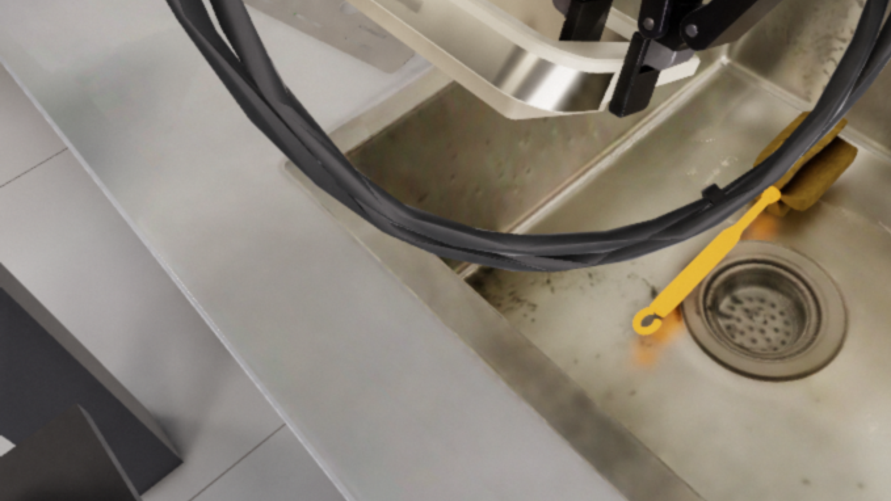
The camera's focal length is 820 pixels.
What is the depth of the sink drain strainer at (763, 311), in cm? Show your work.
Real size: about 7.8 cm
Edges: (705, 311), (818, 311)
Size in pixels = 818 - 705 = 113 px
Distance = focal length * real size / size in pixels = 820 * 7.8 / 113 = 56.6 cm
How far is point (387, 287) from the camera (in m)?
0.409
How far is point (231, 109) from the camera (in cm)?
49.9
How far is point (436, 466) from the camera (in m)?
0.350
